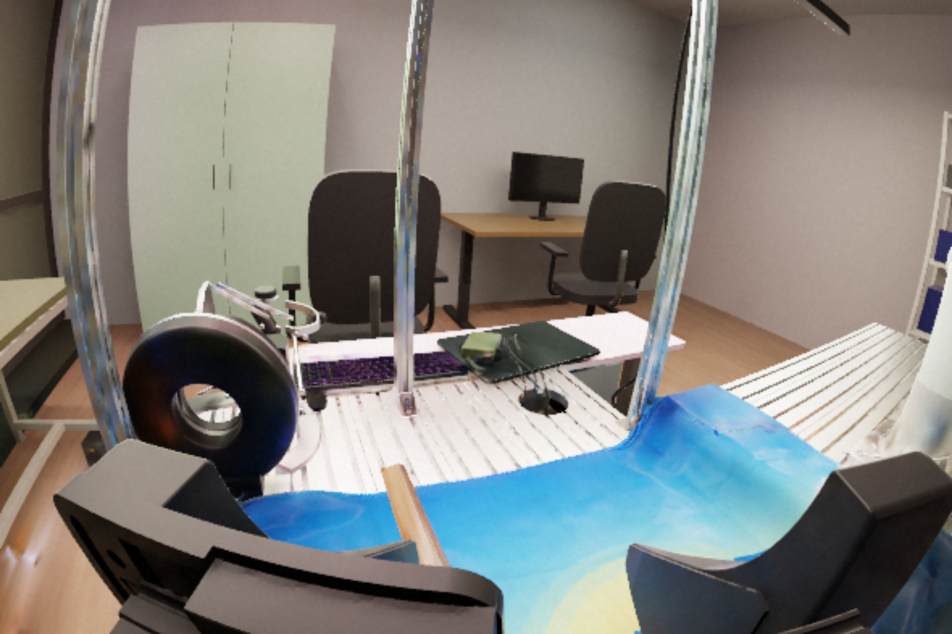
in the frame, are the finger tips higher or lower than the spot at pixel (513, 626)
Higher.
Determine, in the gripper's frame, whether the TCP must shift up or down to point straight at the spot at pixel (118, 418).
Down.
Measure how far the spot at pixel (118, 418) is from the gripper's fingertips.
Around 42.4 centimetres.
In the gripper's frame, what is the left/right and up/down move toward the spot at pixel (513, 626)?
0.9 centimetres left, then 33.4 centimetres down.
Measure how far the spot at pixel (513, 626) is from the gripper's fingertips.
Around 37.4 centimetres.
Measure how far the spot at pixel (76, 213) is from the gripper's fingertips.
Around 41.8 centimetres.
